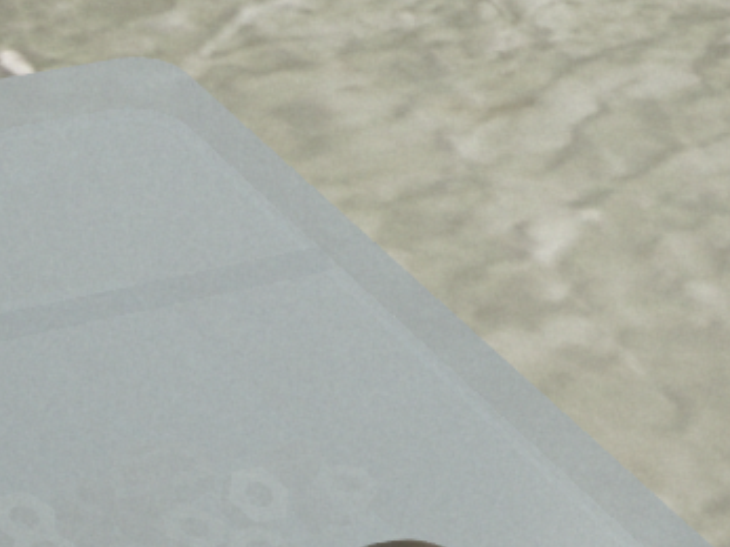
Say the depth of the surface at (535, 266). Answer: around 45.7 cm
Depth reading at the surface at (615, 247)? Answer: around 46.4 cm
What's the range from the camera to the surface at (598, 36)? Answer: around 52.0 cm
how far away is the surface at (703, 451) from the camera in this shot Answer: around 42.2 cm
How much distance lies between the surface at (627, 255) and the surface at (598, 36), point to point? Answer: around 6.7 cm
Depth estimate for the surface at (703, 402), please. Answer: around 43.1 cm
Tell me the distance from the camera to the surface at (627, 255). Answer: around 46.2 cm
